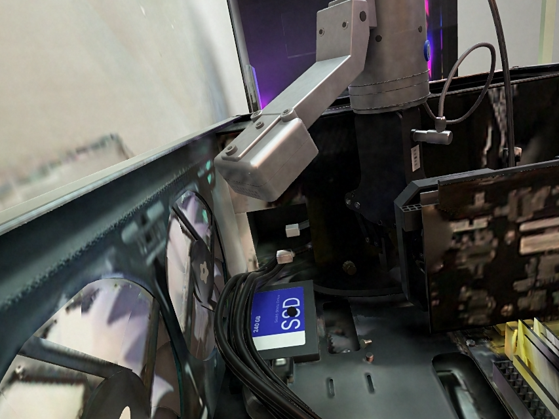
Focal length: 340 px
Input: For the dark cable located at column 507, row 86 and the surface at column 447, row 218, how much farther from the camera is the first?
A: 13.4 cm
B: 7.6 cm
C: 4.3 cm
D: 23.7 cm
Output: B
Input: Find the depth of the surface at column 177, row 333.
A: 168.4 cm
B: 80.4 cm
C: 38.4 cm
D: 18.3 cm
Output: D
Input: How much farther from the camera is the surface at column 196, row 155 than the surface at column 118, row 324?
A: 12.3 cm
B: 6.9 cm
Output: A
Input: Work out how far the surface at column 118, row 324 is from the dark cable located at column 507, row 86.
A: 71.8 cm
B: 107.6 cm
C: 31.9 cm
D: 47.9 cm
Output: C
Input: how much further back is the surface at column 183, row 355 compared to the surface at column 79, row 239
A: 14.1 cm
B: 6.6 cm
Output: B
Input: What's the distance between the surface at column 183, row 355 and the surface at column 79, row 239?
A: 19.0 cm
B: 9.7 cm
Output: B
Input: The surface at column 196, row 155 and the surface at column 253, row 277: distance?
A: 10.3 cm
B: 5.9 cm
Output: A
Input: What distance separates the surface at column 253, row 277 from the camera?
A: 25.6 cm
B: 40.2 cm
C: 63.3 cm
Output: A
